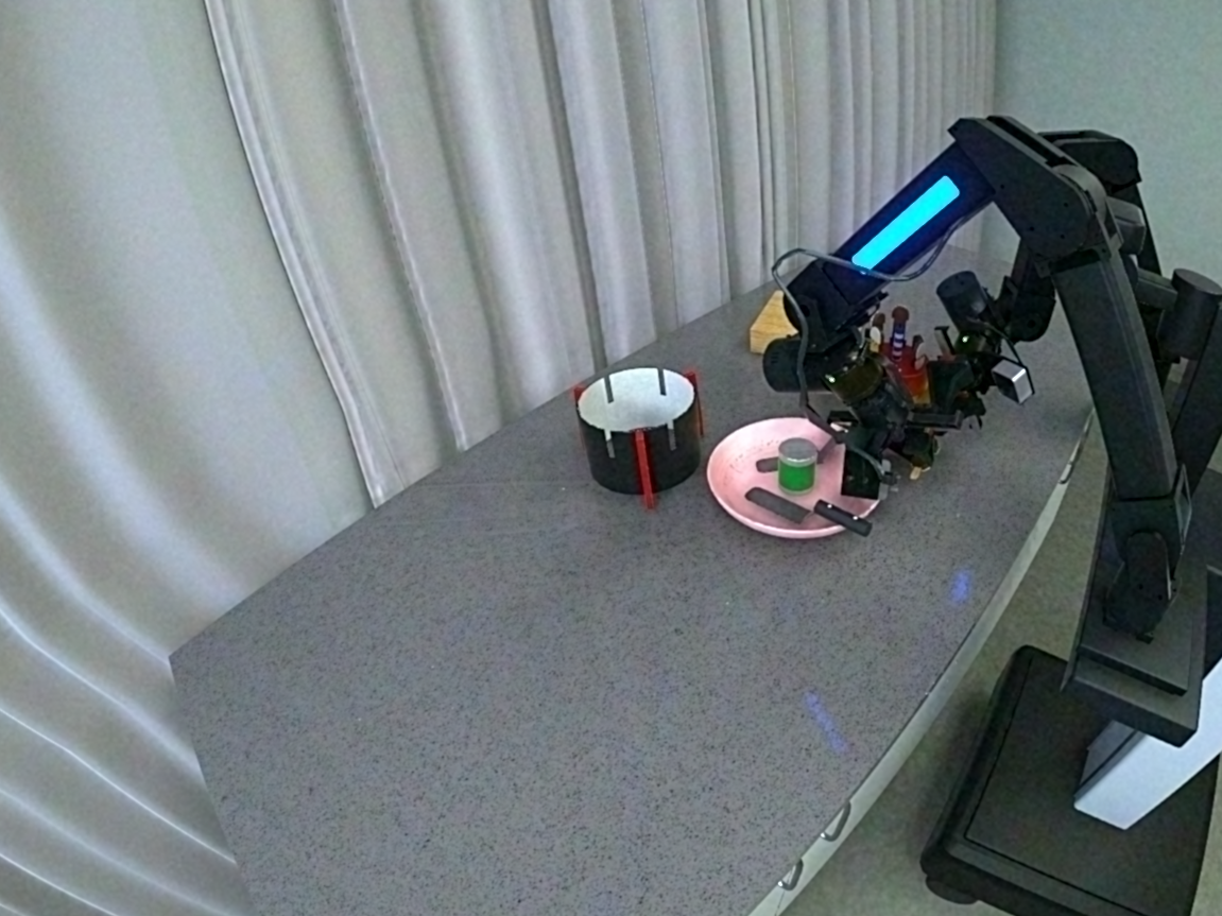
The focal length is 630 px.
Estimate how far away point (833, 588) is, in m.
0.670
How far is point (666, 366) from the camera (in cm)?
106.0
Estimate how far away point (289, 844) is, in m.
0.500
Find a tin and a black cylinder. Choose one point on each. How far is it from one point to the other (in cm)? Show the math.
Tin: at (801, 473), depth: about 74.6 cm
Black cylinder: at (636, 460), depth: about 76.9 cm
Gap in the image plane: about 20.1 cm
Depth gap = 76.9 - 74.6 = 2.3 cm
Straight-line distance = sqrt(gap in the image plane^2 + depth gap^2) = sqrt(20.1^2 + 2.3^2) = 20.2 cm
